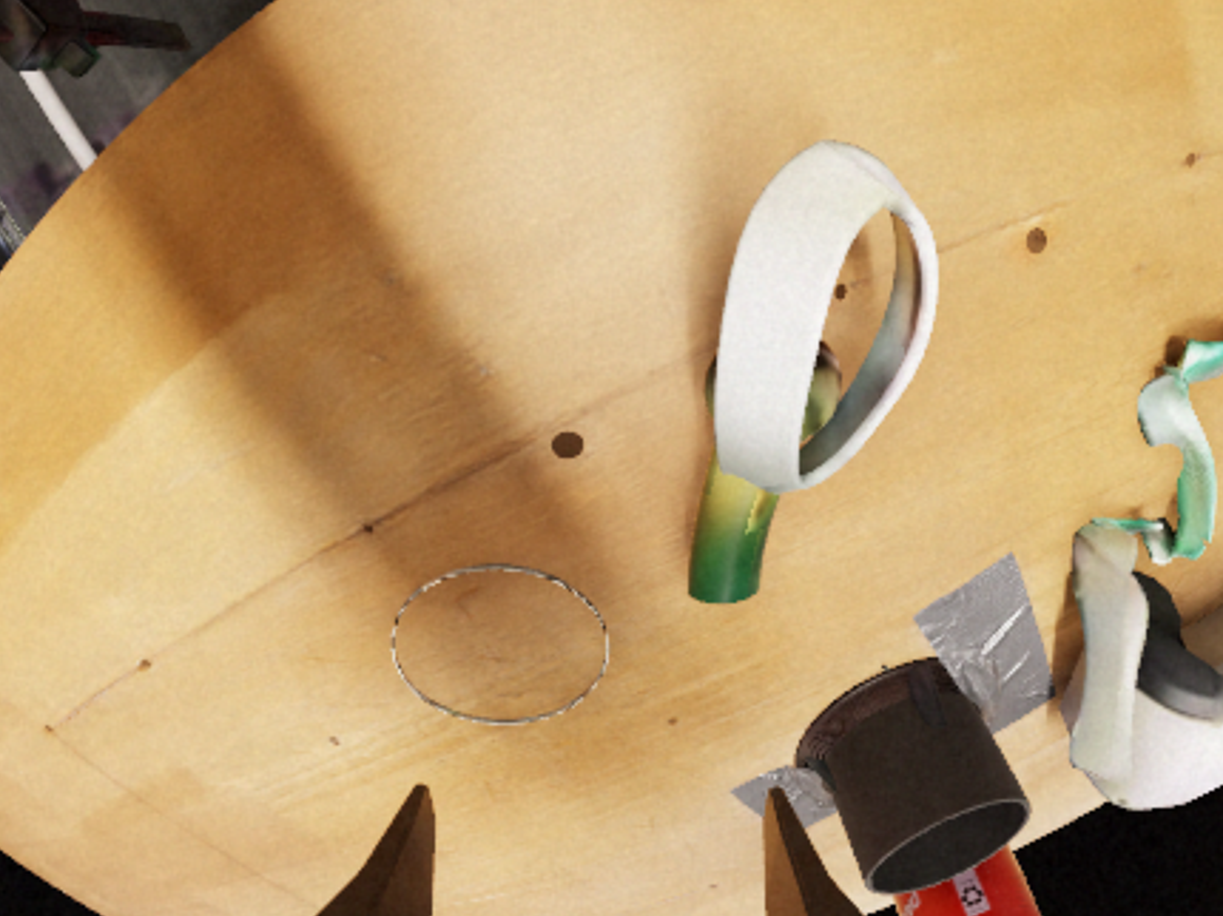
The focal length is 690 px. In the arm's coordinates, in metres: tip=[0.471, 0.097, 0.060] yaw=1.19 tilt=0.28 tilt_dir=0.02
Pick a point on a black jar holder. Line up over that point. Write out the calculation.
Black jar holder: pixel (891, 800)
Spot straight below the gripper: (574, 545)
Offset right in the image: about 0.117 m
Offset up in the image: about -0.099 m
Image right, in the arm's axes = (cos(yaw), sin(yaw)) = (cos(1.19), sin(1.19)) = (0.372, 0.928)
Image up, in the arm's axes = (-sin(yaw), cos(yaw)) = (-0.928, 0.372)
Move = offset right * image right + offset up * image up = 0.117 * (0.372, 0.928) + (-0.099) * (-0.928, 0.372) = (0.135, 0.072) m
Goal = tip + move = (0.471, 0.097) + (0.135, 0.072) = (0.606, 0.169) m
Distance to move = sqrt(0.135^2 + 0.072^2) = 0.153 m
Lined up before the move (within 0.02 m)? 0.153 >= 0.02, so no
